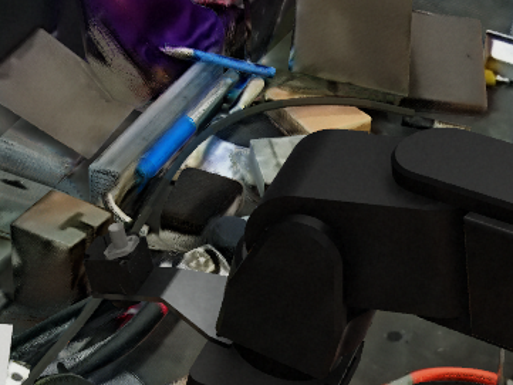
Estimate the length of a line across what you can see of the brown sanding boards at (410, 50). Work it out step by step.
True size ~ 16.5 cm
Endpoints: (293, 28), (484, 64)
Apparent size = sqrt((484 - 293)**2 + (64 - 28)**2) = 194 px
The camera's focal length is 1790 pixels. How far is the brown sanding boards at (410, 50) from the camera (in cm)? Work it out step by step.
Distance from the camera = focal length * true size / apparent size = 1790 * 16.5 / 194 = 152.2 cm
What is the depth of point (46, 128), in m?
1.331
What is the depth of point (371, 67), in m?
1.418
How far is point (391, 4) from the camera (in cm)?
147.2
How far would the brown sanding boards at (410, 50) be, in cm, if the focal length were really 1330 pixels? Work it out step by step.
Distance from the camera = focal length * true size / apparent size = 1330 * 16.5 / 194 = 113.1 cm
